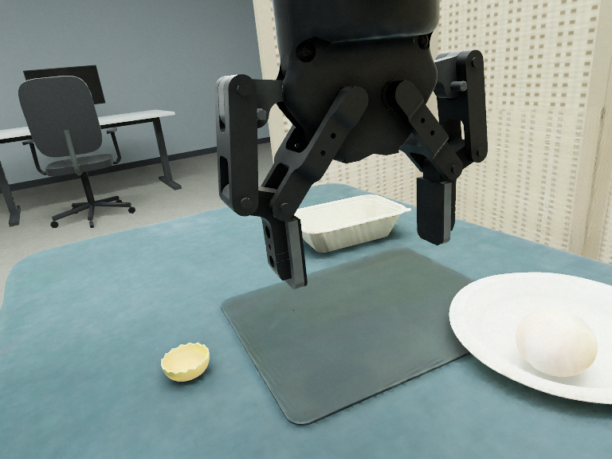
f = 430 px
How far away from the viewer does the yellow toy half eggshell at column 175, row 365 sit?
1: 0.44 m
2: 0.29 m

1: 0.44 m

In terms of distance from the camera, does the dark grey mat at column 318, row 358 exceed the white tray at column 327, row 219?
1: No
2: Yes

1: No

Is the distance from the camera to pixel column 532, row 226 smaller than the distance from the camera to pixel column 441, row 129?
1: No
2: Yes

1: No

Kindly provide the distance between the dark grey mat at column 318, row 358 and the white tray at column 327, row 219.
1: 0.12 m
2: 0.20 m
3: 0.07 m
4: 0.35 m

4: 0.35 m

Let me know the depth of pixel column 225, row 426.
1: 1.49 m
2: 0.18 m
3: 0.36 m
4: 0.73 m

3: 0.36 m

Give the depth of pixel column 467, row 205 relative to the camera.
1: 0.77 m
2: 1.18 m
3: 0.51 m
4: 0.33 m

2: 1.18 m

